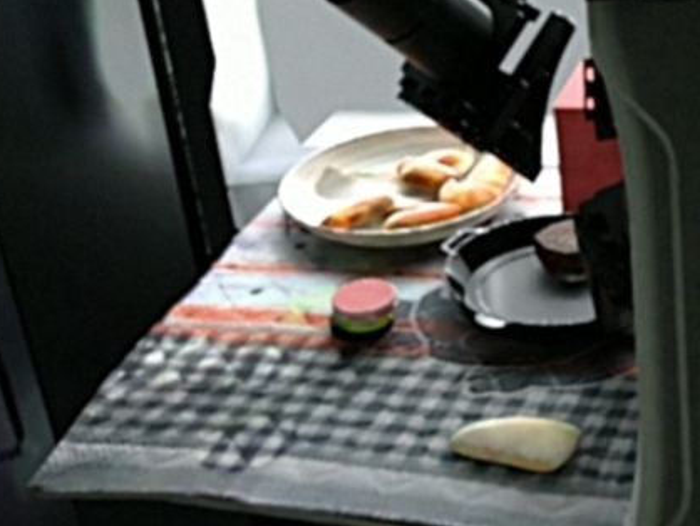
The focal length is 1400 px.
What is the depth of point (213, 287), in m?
1.016
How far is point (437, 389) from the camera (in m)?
0.861
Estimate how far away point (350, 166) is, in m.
1.147
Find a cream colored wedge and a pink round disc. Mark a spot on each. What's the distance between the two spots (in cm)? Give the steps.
Cream colored wedge: pixel (550, 439), depth ≈ 77.4 cm
Pink round disc: pixel (374, 304), depth ≈ 91.2 cm
Offset across the image ≈ 12.3 cm
Depth offset = 91.2 − 77.4 = 13.8 cm
Distance = √(offset across the image² + depth offset²) = √(12.3² + 13.8²) = 18.5 cm
